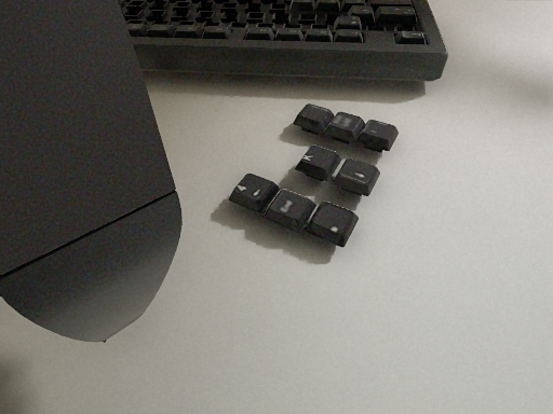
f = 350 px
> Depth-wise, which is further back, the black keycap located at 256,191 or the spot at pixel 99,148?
The black keycap located at 256,191
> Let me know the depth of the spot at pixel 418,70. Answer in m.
Approx. 0.207 m
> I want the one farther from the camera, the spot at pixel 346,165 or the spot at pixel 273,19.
The spot at pixel 273,19
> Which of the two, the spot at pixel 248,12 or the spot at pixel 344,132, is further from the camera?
The spot at pixel 248,12
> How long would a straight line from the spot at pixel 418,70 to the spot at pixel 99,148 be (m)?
Approx. 0.208 m
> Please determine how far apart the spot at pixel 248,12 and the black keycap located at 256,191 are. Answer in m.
Approx. 0.172 m
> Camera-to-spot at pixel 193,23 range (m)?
Approx. 0.245 m
